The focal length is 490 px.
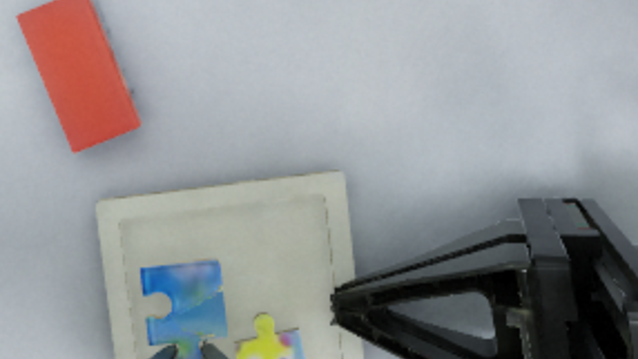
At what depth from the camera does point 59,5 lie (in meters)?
0.167

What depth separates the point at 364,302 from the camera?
0.229 meters

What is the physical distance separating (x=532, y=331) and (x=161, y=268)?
0.407 feet

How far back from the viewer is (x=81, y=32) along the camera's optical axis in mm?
171

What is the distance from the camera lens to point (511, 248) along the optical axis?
0.662 feet

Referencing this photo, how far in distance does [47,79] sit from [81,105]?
1.7cm

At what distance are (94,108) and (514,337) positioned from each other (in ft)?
0.578

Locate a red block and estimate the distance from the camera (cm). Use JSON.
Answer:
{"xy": [81, 90], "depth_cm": 17.6}

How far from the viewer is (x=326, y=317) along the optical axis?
0.240 m

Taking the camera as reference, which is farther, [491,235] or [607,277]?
[491,235]

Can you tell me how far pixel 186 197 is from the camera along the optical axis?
20.8cm

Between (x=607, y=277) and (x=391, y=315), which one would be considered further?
(x=391, y=315)

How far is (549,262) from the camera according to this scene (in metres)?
0.188

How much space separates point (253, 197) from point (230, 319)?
0.184 feet

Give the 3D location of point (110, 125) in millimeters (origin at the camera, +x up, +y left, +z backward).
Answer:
(21, 85, -182)

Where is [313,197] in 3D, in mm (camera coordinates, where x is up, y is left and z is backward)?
(-6, 7, -227)

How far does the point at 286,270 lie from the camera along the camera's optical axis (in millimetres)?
230
